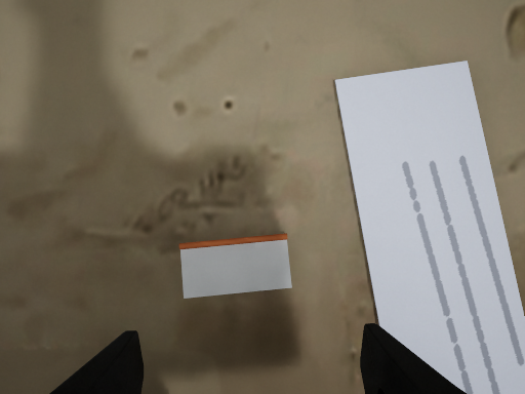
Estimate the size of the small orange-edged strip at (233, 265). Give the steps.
True size ≈ 4.0 cm
Edge pixels: (181, 270), (288, 260)
Apparent size = √((288 - 181)² + (270 - 260)²) = 107 px
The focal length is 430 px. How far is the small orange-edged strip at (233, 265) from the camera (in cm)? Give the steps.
Depth = focal length · true size / apparent size = 430 · 4.0 / 107 = 16.1 cm
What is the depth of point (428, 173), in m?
0.17
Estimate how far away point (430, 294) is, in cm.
15.9
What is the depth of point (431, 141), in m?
0.17
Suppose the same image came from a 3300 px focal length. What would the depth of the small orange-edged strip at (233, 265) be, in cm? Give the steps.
Depth = focal length · true size / apparent size = 3300 · 4.0 / 107 = 123.4 cm
